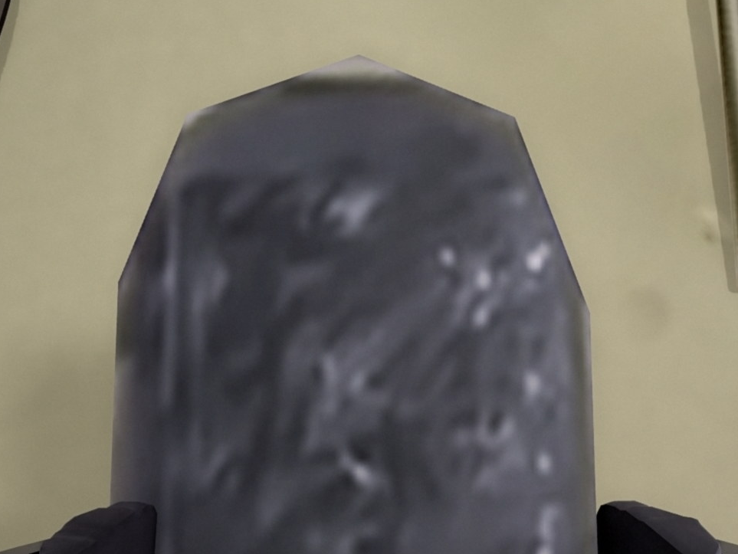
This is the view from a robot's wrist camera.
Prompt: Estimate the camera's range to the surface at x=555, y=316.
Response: Approx. 12.0 cm.

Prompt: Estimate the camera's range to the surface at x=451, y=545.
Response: Approx. 11.5 cm.

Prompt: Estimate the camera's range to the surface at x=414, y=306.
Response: Approx. 12.0 cm.

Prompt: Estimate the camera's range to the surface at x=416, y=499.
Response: Approx. 11.6 cm.

